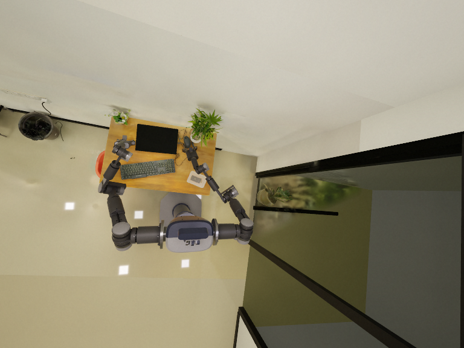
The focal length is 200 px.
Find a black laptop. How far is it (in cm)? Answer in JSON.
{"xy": [156, 134], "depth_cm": 170.6}
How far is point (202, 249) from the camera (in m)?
1.19
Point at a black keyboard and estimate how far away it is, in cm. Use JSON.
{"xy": [162, 167], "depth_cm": 172.9}
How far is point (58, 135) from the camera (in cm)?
212.5
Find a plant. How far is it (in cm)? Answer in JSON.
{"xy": [264, 197], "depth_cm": 259.4}
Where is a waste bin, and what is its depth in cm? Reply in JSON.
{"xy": [38, 130], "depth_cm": 192.3}
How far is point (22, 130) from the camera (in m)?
1.86
